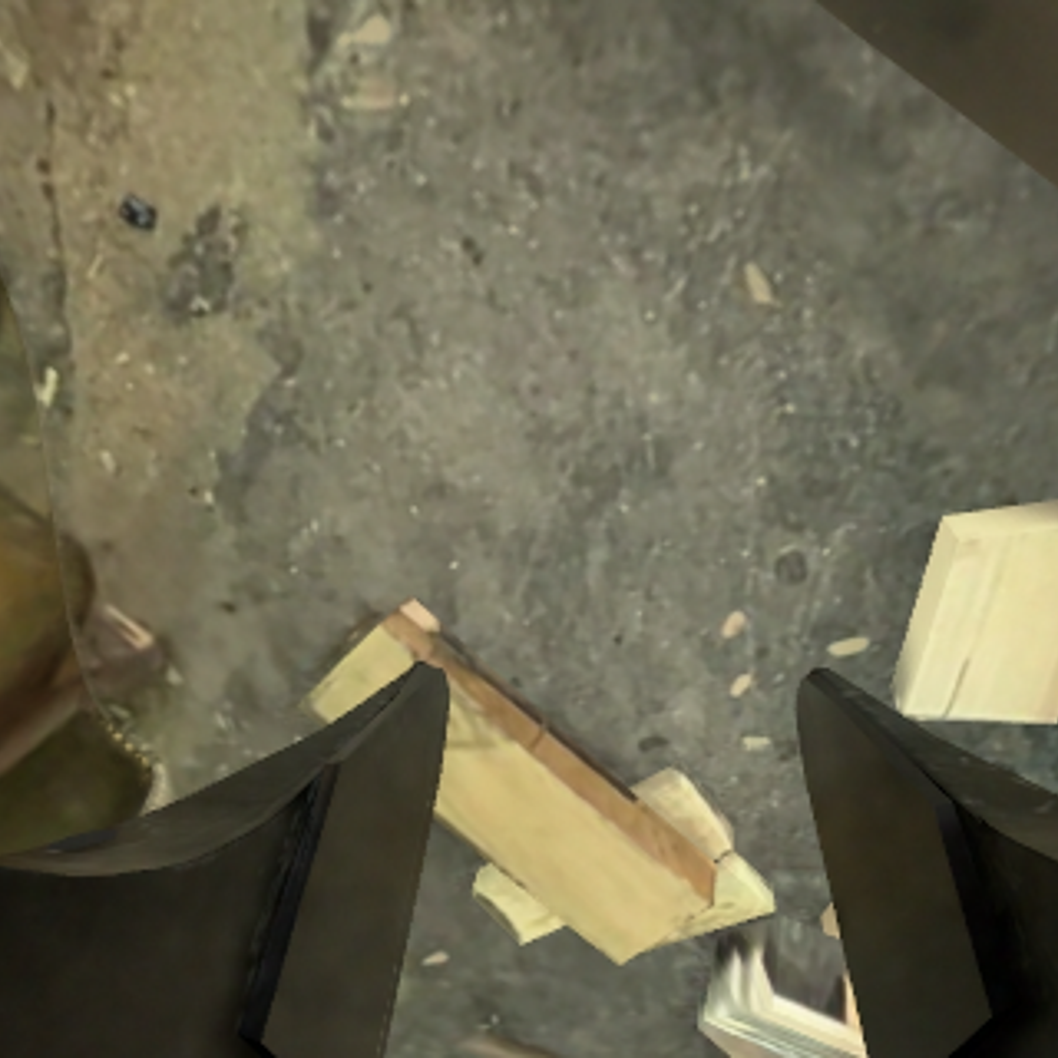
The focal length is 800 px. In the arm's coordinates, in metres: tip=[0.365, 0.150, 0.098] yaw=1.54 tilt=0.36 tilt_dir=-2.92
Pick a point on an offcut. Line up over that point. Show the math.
Offcut: at (990, 629)
Spot straight below the gripper: (635, 538)
Gap right in the picture ≈ 0.077 m
Gap up in the picture ≈ -0.012 m
Picture right, in the arm's axes = (cos(yaw), sin(yaw)) = (cos(1.54), sin(1.54)) = (0.031, 1.000)
Picture up, in the arm's axes = (-sin(yaw), cos(yaw)) = (-1.000, 0.031)
Move = gap right · picture right + gap up · picture up = 0.077 · (0.031, 1.000) + (-0.012) · (-1.000, 0.031) = (0.014, 0.077) m
Target = tip + move = (0.365, 0.150) + (0.014, 0.077) = (0.379, 0.227) m
Distance to move = √(0.014² + 0.077²) = 0.078 m
Lined up before the move (within 0.02 m)? 0.078 ≥ 0.02, so no
